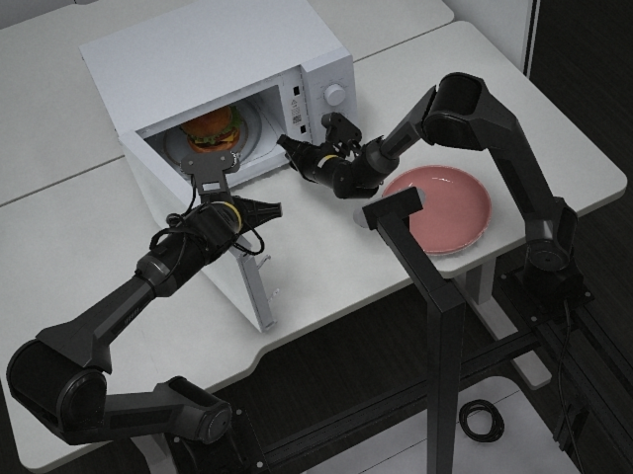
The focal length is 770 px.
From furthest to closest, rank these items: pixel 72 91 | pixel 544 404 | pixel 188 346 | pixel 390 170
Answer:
pixel 544 404 → pixel 72 91 → pixel 188 346 → pixel 390 170

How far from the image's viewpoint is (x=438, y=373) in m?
0.903

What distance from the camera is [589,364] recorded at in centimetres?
204.0

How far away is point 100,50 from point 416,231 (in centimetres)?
68.9

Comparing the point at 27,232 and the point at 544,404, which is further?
the point at 544,404

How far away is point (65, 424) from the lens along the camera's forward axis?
0.798m

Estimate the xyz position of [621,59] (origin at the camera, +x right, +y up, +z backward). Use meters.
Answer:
(1.086, 0.632, -2.717)

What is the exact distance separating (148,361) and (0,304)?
33.4 centimetres

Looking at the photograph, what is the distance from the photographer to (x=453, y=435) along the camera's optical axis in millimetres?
1079

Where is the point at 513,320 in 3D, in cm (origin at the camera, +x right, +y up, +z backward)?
(55.4, -23.5, -214.6)

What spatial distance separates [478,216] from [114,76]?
72.1 cm

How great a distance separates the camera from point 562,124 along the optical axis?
1.557 m

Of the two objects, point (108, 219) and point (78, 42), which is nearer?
point (108, 219)

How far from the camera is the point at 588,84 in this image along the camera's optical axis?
2.662 m

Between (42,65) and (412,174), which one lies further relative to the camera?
(42,65)

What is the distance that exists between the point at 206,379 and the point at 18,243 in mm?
520

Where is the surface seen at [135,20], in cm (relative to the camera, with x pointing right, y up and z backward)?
(-45.5, 54.4, -192.5)

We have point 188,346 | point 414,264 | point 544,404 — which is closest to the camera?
point 414,264

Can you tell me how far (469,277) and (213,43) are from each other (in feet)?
3.393

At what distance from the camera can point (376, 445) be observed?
1.406 m

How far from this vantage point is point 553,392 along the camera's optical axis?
2.006m

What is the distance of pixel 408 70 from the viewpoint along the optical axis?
1705mm

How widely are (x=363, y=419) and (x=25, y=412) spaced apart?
1.884ft
